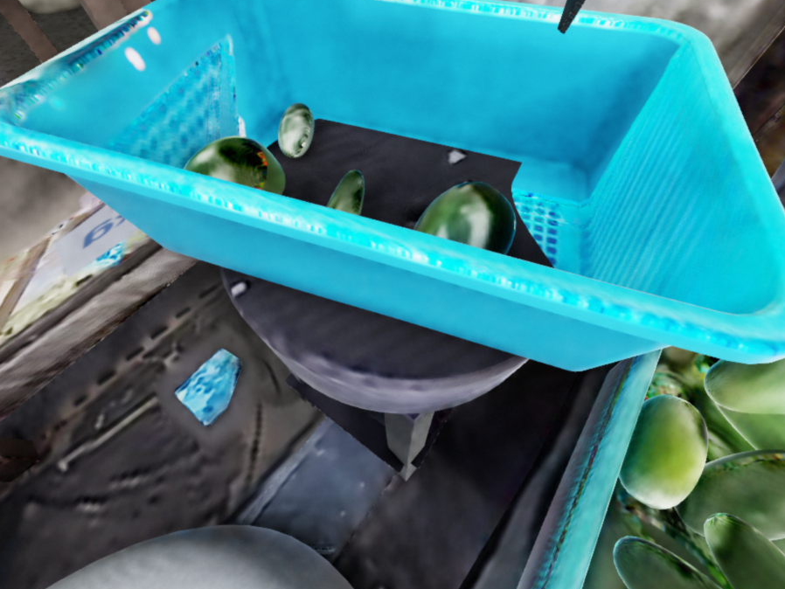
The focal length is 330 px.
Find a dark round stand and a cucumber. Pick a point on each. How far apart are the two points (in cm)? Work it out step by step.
Dark round stand: at (315, 343), depth ≈ 20.9 cm
Cucumber: at (293, 123), depth ≈ 29.1 cm
Difference across the image ≈ 18.1 cm
Depth difference = 29.1 - 20.9 = 8.2 cm
Total distance = √(difference across the image² + depth difference²) = √(18.1² + 8.2²) = 19.9 cm
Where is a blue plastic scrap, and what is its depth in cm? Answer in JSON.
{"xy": [200, 394], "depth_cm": 62.1}
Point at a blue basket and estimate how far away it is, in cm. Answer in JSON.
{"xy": [643, 249], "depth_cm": 18.9}
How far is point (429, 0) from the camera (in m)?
0.244
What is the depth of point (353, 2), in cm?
26.1
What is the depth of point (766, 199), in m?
0.133
